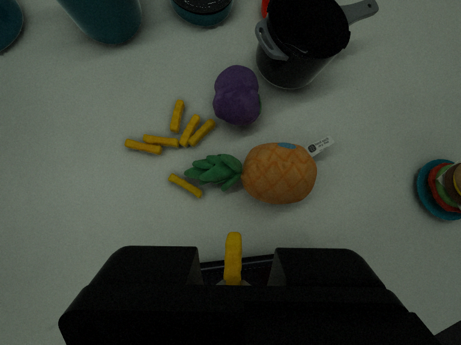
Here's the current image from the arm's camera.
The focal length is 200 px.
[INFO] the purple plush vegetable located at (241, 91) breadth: 6.5 cm
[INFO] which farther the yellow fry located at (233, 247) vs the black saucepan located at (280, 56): the black saucepan
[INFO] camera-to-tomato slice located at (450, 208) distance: 30.4 cm
